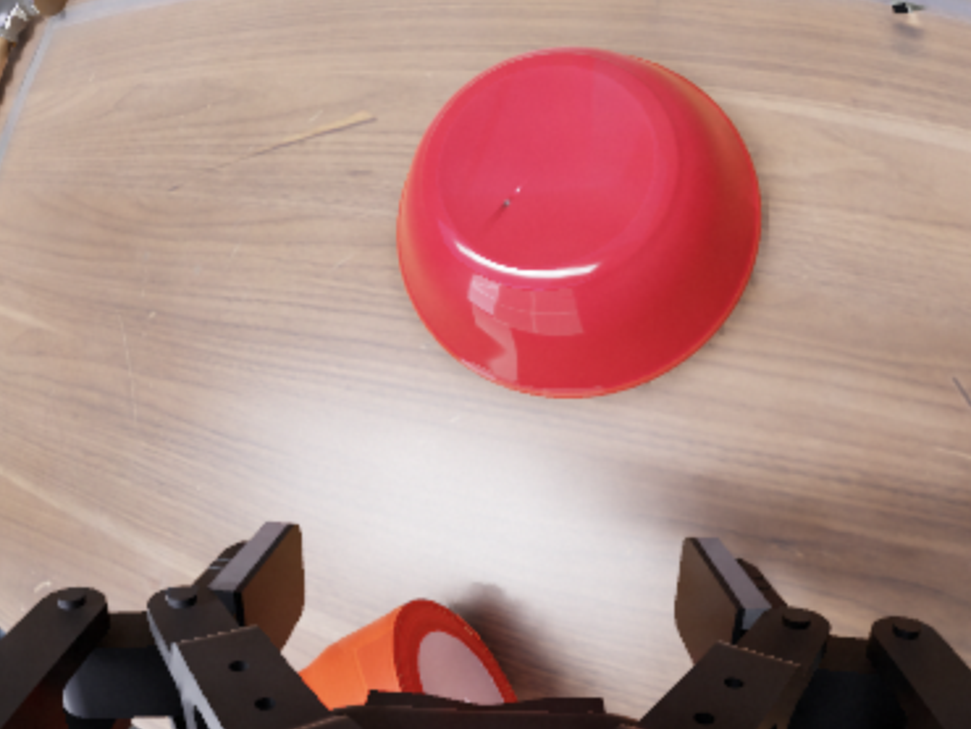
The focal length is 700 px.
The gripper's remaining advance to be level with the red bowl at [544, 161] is 113 millimetres.
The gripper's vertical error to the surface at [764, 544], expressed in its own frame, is 42 millimetres down.
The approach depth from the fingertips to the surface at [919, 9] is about 139 millimetres.
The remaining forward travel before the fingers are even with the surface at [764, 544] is 104 millimetres.
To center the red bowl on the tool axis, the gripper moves 18 millimetres right and 104 millimetres up.
